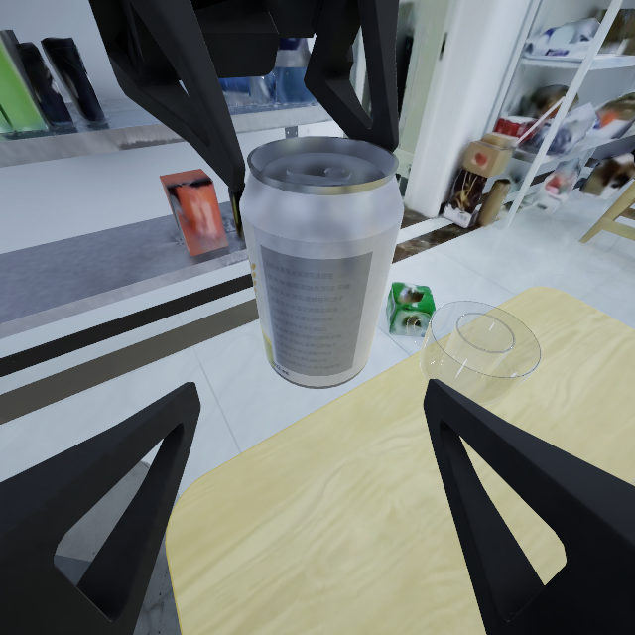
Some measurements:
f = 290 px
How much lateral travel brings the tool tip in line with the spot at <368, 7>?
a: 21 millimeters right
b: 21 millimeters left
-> a
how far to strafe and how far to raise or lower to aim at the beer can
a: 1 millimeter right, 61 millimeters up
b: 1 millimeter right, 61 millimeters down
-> a
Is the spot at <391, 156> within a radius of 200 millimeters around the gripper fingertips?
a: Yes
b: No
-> a
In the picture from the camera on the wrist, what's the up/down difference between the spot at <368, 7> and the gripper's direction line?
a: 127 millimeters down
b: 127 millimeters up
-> b
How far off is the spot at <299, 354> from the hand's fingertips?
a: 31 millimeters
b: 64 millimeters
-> a
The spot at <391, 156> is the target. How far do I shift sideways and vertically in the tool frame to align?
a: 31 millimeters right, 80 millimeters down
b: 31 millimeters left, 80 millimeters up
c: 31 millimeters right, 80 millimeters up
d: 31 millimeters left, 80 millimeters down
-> c
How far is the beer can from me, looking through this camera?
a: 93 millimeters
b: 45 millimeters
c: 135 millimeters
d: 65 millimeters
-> a
